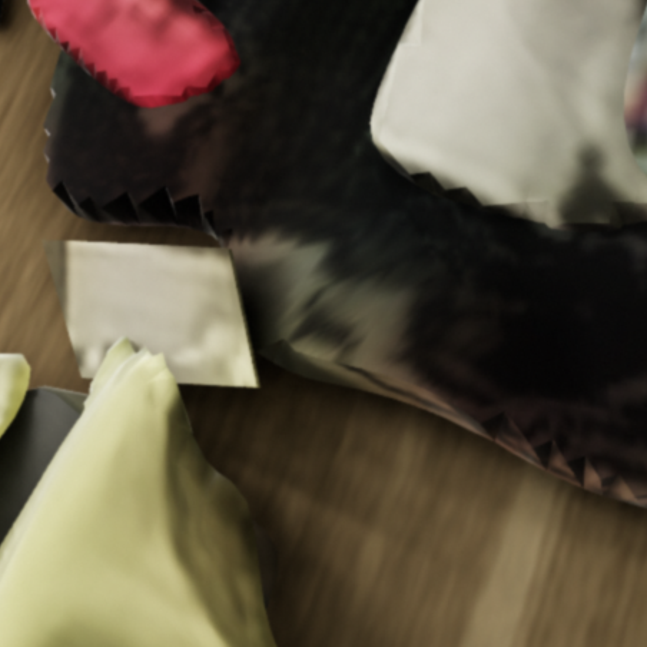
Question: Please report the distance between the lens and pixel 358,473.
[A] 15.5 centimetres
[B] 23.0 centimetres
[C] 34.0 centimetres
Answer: B

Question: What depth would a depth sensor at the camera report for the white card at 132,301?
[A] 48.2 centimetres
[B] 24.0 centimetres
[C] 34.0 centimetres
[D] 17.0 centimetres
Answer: B

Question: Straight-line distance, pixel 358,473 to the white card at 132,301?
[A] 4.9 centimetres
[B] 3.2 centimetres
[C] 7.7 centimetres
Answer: C

